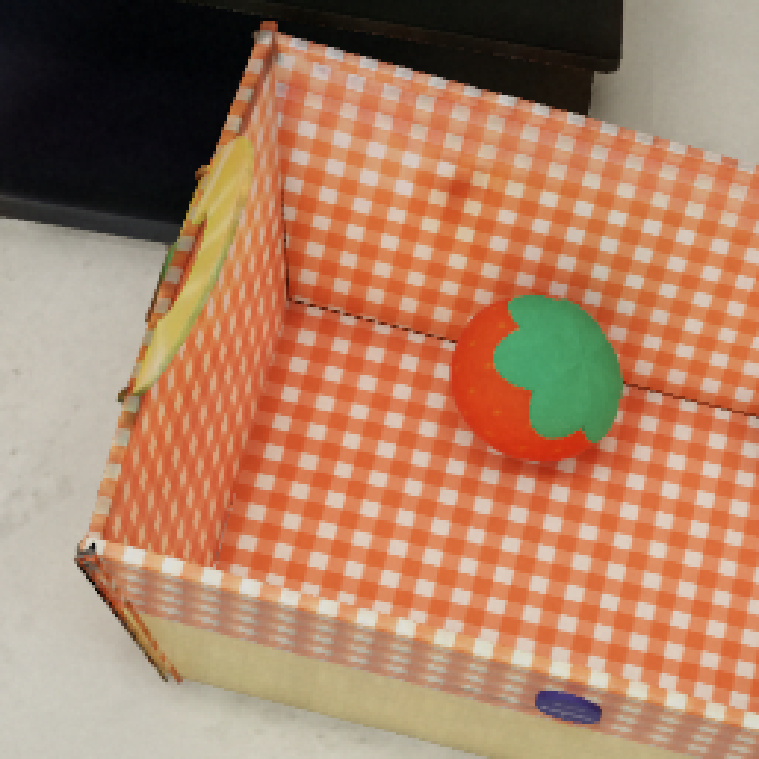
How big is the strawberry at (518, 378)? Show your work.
Actual size ≈ 5.2 cm
Edge pixels: (448, 378), (623, 378)
Apparent size = 623 - 448 = 175 px
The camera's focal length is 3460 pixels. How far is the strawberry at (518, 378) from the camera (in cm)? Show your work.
Depth = focal length * actual size / apparent size = 3460 * 5.2 / 175 = 102.8 cm
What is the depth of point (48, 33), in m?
1.099
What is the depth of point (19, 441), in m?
1.036
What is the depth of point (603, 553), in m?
1.037
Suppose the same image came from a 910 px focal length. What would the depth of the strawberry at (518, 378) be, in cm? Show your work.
Depth = focal length * actual size / apparent size = 910 * 5.2 / 175 = 27.0 cm
